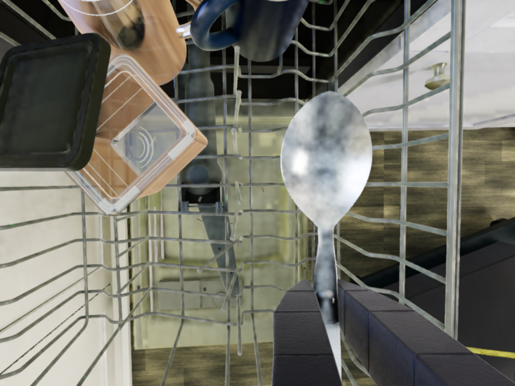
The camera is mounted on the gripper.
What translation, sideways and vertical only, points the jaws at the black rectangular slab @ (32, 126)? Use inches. 7.7in to the left; 3.9in up
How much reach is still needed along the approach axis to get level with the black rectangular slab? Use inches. 2.5in
